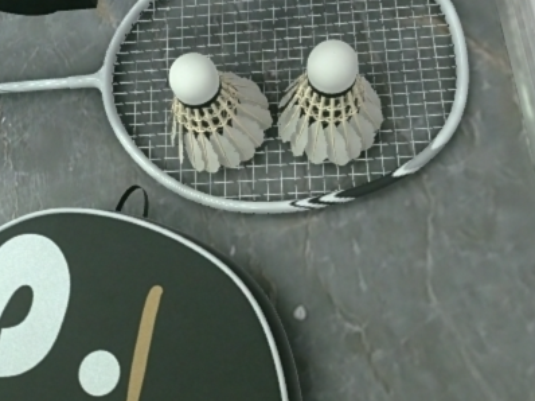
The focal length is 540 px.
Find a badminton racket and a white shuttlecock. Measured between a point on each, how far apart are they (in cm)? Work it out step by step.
Badminton racket: at (441, 0), depth ≈ 35.5 cm
White shuttlecock: at (195, 67), depth ≈ 27.5 cm
Offset in the image plane ≈ 16.7 cm
Depth offset = 35.5 - 27.5 = 8.0 cm
Distance = √(offset in the image plane² + depth offset²) = √(16.7² + 8.0²) = 18.5 cm
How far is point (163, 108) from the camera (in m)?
0.371
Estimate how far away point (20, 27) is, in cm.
40.7
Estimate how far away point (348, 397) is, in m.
0.303
